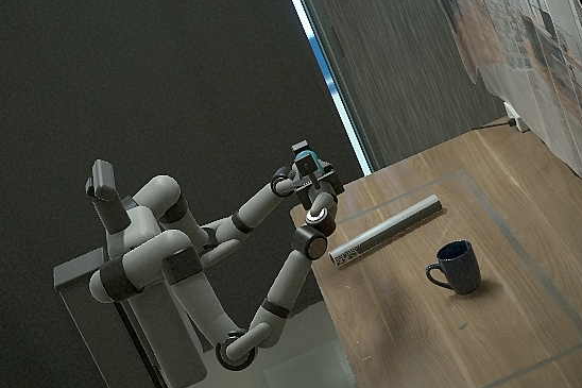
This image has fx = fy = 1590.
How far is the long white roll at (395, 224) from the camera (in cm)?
409.0
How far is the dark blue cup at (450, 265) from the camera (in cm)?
363.0
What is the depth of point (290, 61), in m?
5.44
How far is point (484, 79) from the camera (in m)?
4.51
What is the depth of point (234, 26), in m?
5.37
